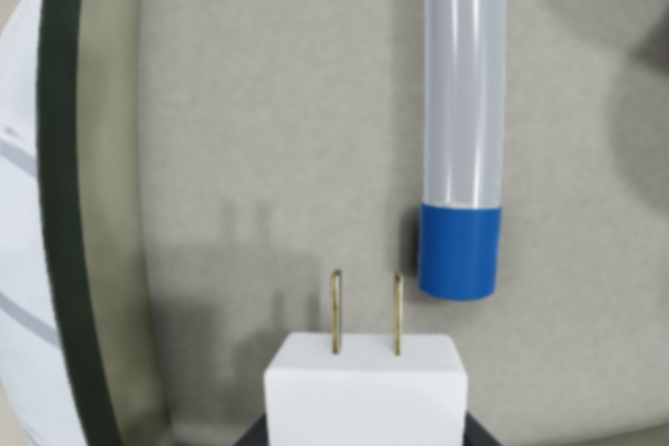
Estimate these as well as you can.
Prompt: Along the gripper's pointing direction, how far is the fingertip plane from the clear plastic tube at [459, 19], in centimetres?
Response: 5.2 centimeters

Prompt: Give the two-axis move, ignoring depth, that centers the gripper on the clear plastic tube at [459, 19]. (in centimetres)
Response: right by 2.7 centimeters / up by 9.5 centimeters

